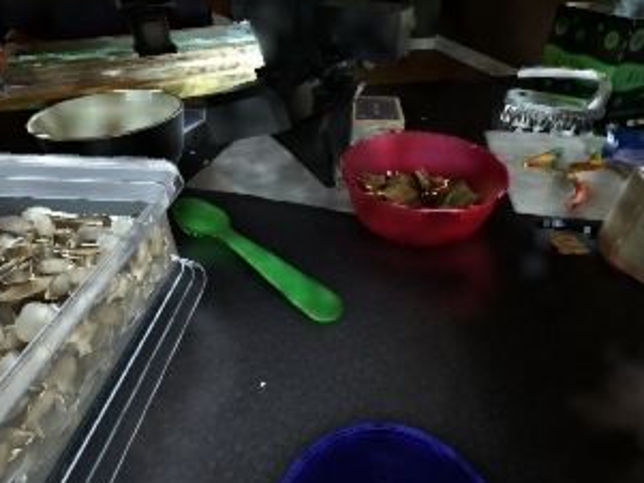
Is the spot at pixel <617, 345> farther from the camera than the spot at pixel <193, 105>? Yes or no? no
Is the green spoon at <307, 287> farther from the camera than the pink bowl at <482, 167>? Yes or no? no
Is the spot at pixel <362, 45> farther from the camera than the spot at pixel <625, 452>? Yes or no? yes
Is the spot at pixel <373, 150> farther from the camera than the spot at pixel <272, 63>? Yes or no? yes
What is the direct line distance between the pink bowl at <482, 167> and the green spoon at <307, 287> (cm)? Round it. approx. 17 cm
